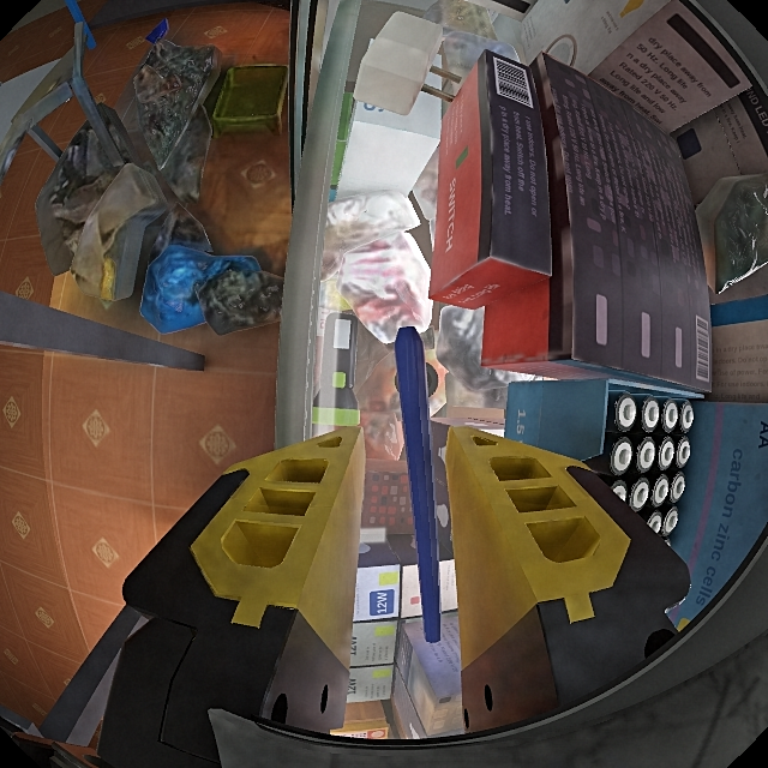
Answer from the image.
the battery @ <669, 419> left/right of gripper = right
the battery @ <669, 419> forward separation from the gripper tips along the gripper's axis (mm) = 5
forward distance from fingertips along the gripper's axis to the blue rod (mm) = 9
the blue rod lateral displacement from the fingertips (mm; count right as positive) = +6
